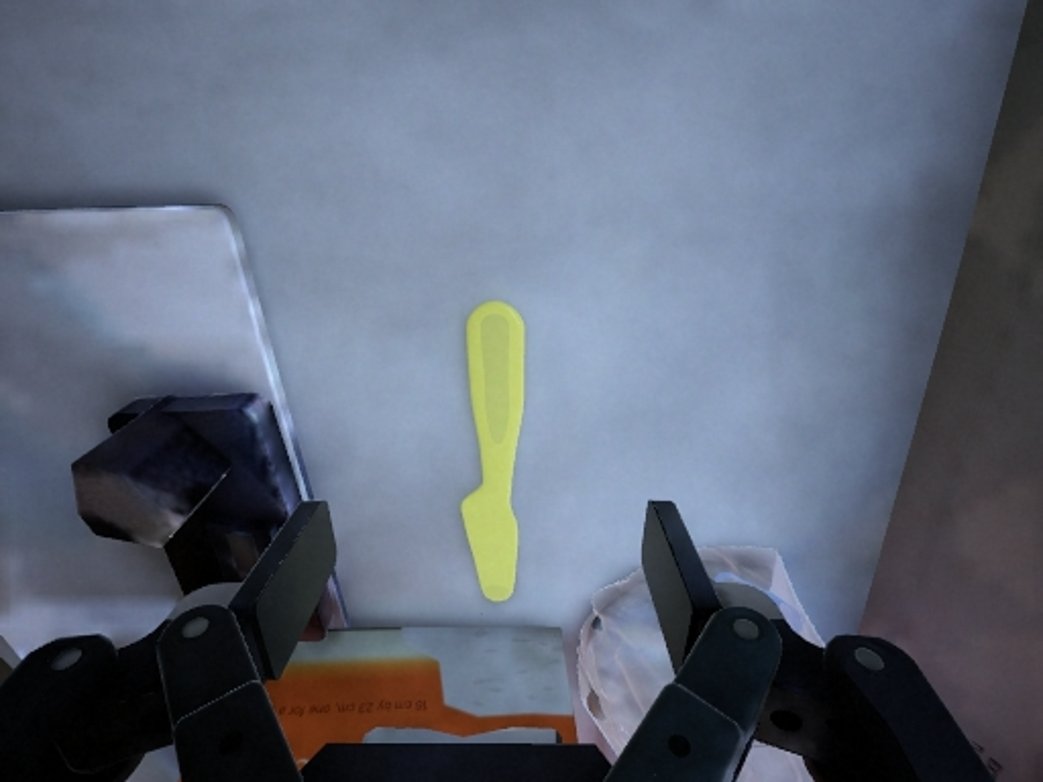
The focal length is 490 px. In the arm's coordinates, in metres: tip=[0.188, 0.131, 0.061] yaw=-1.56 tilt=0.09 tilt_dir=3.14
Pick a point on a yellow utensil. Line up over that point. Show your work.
Yellow utensil: at (506, 373)
Where the gripper would land: (499, 395)
Error right in the picture ≈ 0.003 m
Error up in the picture ≈ 0.010 m
Picture right, in the arm's axes = (cos(yaw), sin(yaw)) = (cos(-1.56), sin(-1.56)) = (0.011, -1.000)
Picture up, in the arm's axes = (-sin(yaw), cos(yaw)) = (1.000, 0.011)
Move = error right × picture right + error up × picture up = 0.003 × (0.011, -1.000) + 0.010 × (1.000, 0.011) = (0.010, -0.003) m
Target = tip + move = (0.188, 0.131) + (0.010, -0.003) = (0.198, 0.128) m
Length of the move = √(0.010² + (-0.003)²) = 0.010 m
Already lined up (within 0.02 m)? 0.010 < 0.02, so yes
